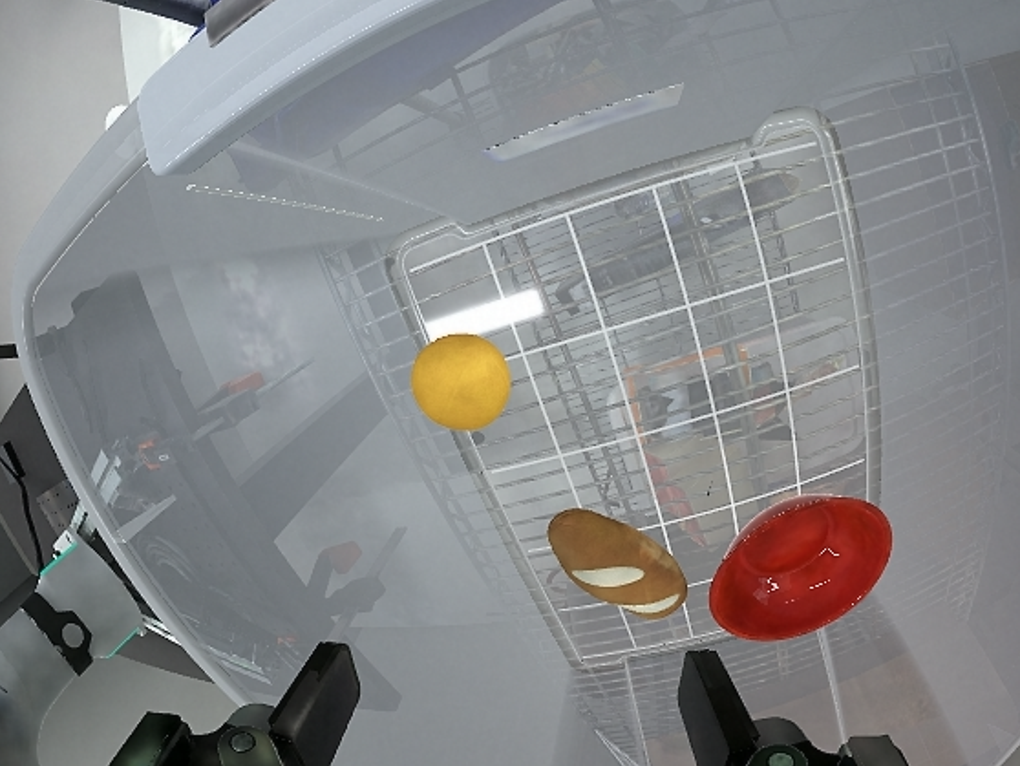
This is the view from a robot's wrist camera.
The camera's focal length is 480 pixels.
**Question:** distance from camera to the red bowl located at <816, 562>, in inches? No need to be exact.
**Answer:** 14 inches.

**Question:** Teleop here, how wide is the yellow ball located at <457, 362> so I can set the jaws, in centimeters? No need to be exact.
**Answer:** 6 centimeters.

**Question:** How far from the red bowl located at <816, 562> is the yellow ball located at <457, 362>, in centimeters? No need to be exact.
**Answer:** 36 centimeters.

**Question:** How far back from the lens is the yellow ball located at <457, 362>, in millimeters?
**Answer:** 278 millimeters.

